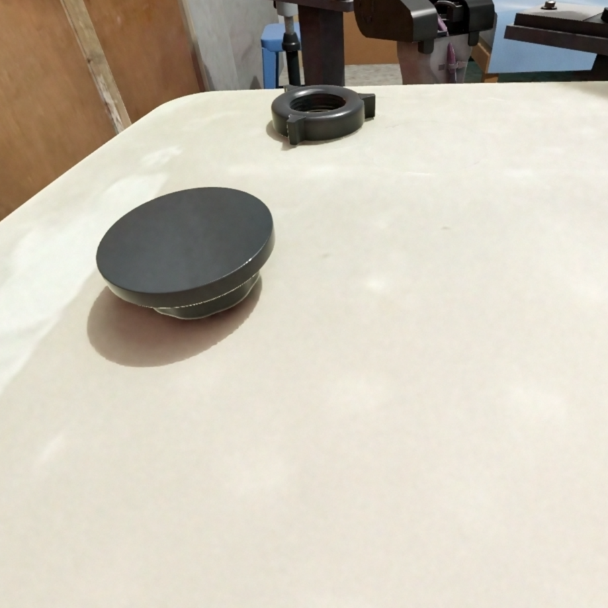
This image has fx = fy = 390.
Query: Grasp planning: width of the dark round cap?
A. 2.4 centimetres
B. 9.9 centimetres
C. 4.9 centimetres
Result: C
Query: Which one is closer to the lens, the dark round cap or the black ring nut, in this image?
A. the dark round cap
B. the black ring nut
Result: A
